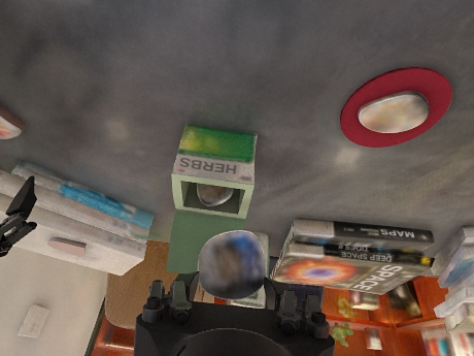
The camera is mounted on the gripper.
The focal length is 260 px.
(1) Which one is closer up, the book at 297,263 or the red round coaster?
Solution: The red round coaster
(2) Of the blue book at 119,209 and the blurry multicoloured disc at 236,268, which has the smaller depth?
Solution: The blurry multicoloured disc
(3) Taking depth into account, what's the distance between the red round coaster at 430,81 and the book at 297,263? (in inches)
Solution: Around 13 inches
